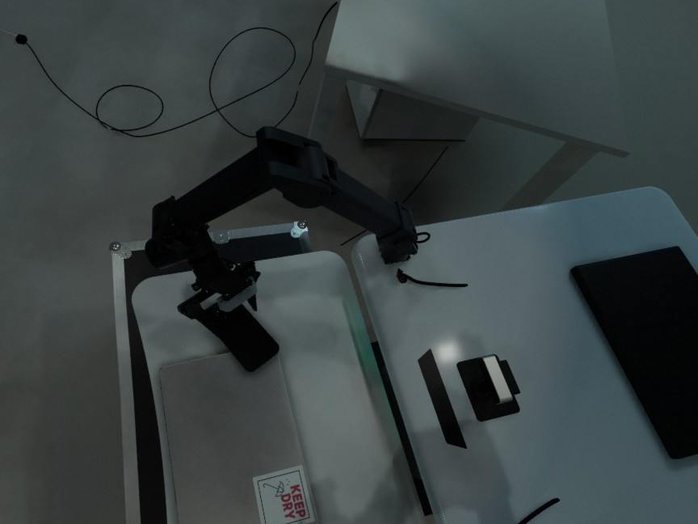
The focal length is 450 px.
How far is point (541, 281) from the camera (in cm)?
95.2
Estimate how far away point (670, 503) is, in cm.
78.1
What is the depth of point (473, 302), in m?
0.92
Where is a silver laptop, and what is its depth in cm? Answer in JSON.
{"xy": [249, 424], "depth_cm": 82.9}
